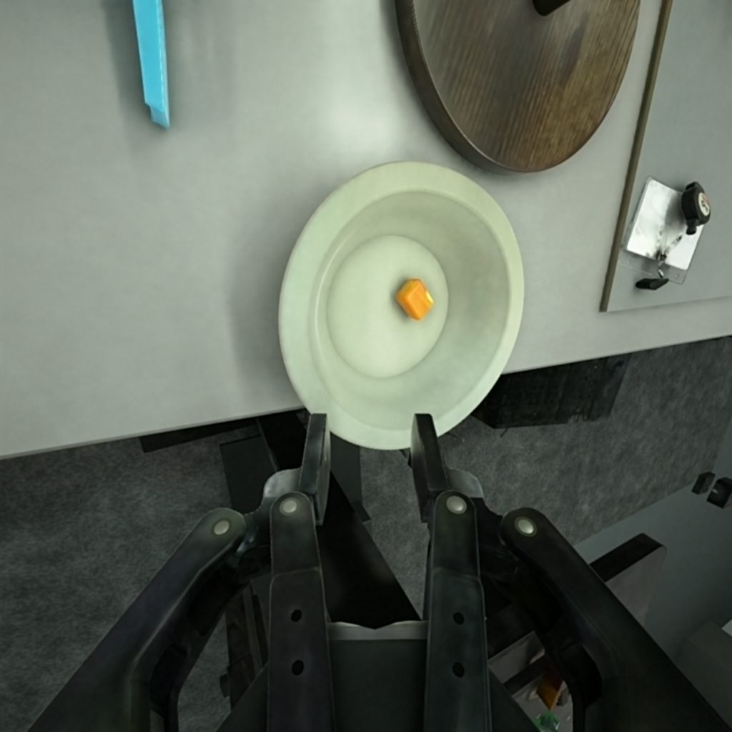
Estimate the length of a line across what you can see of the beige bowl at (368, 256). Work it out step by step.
Real size: about 15.1 cm
Edges: (354, 443), (446, 167)
Apparent size = sqrt((446 - 354)^2 + (443 - 167)^2) = 291 px
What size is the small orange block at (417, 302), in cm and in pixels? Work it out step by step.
Real size: about 2.3 cm
Edges: (405, 284), (425, 313)
Apparent size = sqrt((425 - 405)^2 + (313 - 284)^2) = 35 px
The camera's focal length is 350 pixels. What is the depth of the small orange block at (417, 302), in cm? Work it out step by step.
Depth = focal length * real size / apparent size = 350 * 2.3 / 35 = 23.0 cm
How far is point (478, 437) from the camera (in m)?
1.413
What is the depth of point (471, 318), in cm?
23.6
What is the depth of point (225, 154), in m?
0.163
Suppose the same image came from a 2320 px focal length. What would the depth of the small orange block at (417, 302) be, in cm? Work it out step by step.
Depth = focal length * real size / apparent size = 2320 * 2.3 / 35 = 152.5 cm
